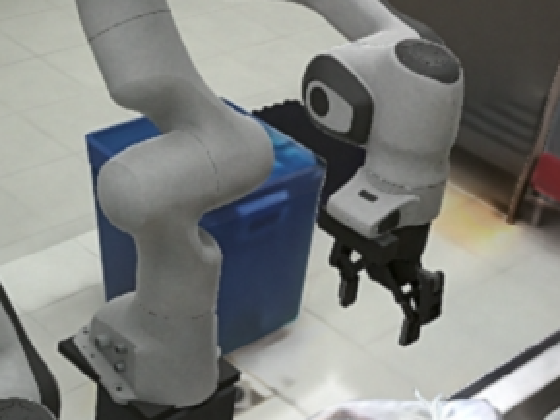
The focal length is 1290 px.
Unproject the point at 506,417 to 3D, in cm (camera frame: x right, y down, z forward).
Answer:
(33.1, 30.2, 185.4)

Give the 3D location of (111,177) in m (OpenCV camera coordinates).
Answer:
(-0.201, -0.039, 1.544)

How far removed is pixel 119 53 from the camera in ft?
5.183

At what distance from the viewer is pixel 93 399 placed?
300.5 centimetres

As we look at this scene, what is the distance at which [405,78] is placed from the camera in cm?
127.0

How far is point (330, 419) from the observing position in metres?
1.614

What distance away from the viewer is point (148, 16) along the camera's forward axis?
158.3 centimetres

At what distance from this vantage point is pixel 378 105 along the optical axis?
1304 mm

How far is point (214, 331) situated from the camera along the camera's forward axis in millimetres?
1761

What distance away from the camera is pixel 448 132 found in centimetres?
129.9

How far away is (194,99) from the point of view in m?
1.604
